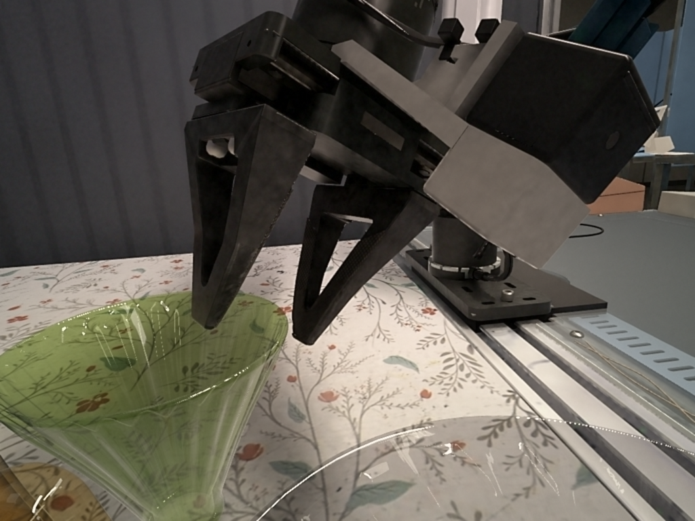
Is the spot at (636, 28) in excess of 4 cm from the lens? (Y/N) Y
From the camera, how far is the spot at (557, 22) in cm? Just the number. 66.2
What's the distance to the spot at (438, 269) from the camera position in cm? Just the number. 40.1
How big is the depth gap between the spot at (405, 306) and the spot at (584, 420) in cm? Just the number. 15.3
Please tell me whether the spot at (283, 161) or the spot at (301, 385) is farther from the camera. spot at (301, 385)
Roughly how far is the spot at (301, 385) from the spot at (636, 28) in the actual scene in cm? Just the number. 23.0
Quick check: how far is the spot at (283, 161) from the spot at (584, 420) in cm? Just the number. 20.5
